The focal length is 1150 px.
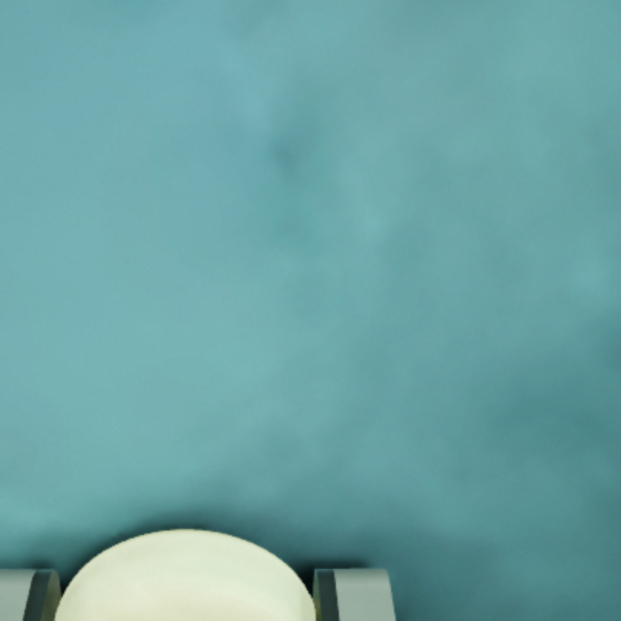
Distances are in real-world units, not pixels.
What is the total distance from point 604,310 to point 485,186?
17 millimetres

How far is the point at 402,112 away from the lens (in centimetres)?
9.0

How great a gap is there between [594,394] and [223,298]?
0.116 feet

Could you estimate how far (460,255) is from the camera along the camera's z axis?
98mm

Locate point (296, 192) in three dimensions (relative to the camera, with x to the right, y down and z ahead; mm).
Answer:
(-1, -10, 93)

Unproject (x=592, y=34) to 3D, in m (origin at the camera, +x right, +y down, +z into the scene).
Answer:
(0.021, -0.021, 0.088)

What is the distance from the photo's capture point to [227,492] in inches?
4.35

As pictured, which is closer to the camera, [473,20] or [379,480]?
[473,20]

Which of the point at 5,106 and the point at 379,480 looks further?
the point at 379,480

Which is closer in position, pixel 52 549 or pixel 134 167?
pixel 134 167

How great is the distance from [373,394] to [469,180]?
0.023 metres

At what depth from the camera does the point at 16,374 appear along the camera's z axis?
10.2cm

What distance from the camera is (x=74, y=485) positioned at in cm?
10.9

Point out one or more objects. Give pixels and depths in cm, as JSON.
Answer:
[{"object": "small cream disc", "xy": [154, 620], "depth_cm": 10.4}]

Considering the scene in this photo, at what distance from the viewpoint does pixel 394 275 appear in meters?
0.098

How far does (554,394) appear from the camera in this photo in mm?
106

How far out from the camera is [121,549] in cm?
10.7

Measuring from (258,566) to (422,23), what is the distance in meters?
0.052
